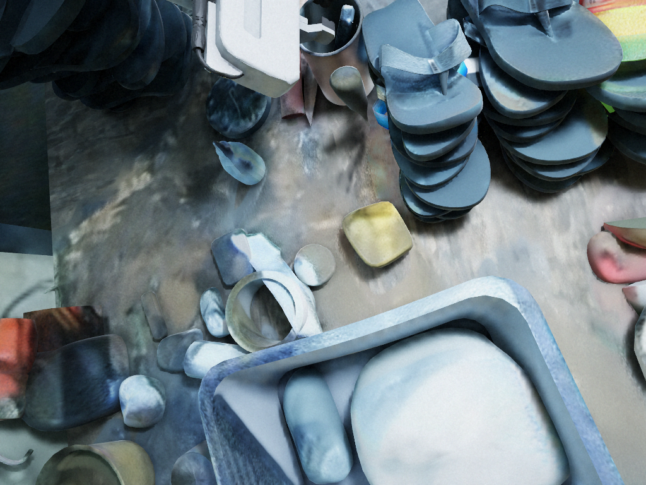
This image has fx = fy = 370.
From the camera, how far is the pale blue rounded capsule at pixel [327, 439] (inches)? 16.1 inches
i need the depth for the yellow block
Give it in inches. 17.1 inches
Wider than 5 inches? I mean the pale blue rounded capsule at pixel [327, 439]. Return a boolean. false
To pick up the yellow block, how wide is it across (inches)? 2.6 inches
